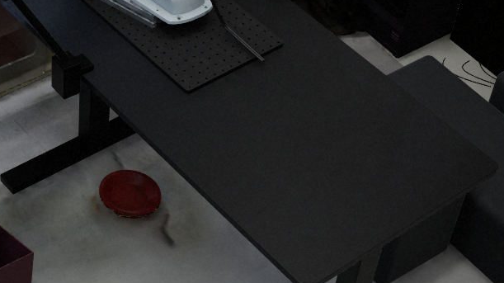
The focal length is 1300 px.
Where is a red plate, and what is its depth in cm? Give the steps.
Location: (128, 196)
Endpoints: (99, 193), (160, 193)
Size in pixels = 160 − 99 = 61 px
Actual size ≈ 17.4 cm
Distance = focal length × actual size / size in pixels = 1300 × 17.4 / 61 = 370.8 cm
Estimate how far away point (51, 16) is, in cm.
312.3
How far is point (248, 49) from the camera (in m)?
3.062
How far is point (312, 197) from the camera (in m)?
2.788
